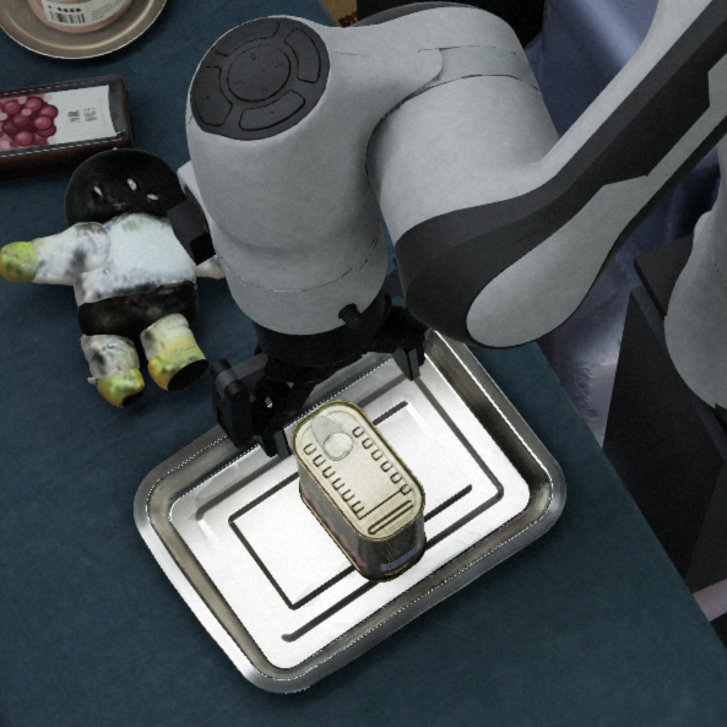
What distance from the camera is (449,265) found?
109.9 centimetres

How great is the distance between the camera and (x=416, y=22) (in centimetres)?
115.4

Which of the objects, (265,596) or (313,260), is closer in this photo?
(313,260)

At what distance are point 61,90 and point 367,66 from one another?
1.914 feet

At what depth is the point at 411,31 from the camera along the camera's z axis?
1.148 meters

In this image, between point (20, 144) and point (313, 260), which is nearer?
point (313, 260)

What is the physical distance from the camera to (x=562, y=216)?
1.085 meters

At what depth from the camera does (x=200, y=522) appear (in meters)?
1.577

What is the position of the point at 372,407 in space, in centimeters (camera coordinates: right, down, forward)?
(0.6, 3.0, 160.4)

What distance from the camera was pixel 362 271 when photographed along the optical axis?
3.997 feet

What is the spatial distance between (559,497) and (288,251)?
1.456ft

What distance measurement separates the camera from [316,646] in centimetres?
154.1

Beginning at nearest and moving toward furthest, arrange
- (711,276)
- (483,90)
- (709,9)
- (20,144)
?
(709,9)
(483,90)
(711,276)
(20,144)

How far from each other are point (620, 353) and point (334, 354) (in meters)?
0.505

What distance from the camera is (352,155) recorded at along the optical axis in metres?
1.144

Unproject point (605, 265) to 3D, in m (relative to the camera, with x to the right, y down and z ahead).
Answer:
(0.116, -0.047, 1.126)

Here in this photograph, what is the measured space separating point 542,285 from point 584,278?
25 millimetres

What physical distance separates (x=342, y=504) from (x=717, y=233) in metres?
0.291

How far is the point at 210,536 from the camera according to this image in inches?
61.91

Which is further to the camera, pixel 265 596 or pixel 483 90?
pixel 265 596

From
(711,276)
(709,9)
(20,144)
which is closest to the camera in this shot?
(709,9)

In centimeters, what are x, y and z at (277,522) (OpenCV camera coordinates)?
(-5.8, 10.8, 157.5)

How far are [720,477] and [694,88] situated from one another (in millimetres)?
612
